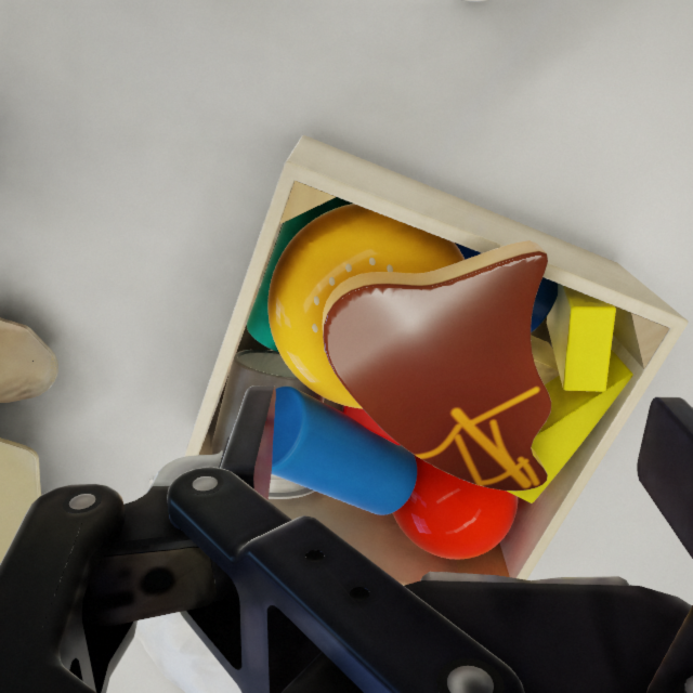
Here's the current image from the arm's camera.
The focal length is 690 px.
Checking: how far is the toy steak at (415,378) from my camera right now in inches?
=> In this image, the depth of the toy steak at (415,378) is roughly 8.1 in.
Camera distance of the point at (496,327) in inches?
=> The distance from the camera to the point at (496,327) is 7.8 in.
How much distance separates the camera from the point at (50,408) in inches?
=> From the lens, the point at (50,408) is about 11.6 in away.
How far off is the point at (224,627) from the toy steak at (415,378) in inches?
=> The straight-line distance between the toy steak at (415,378) and the point at (224,627) is 4.2 in.
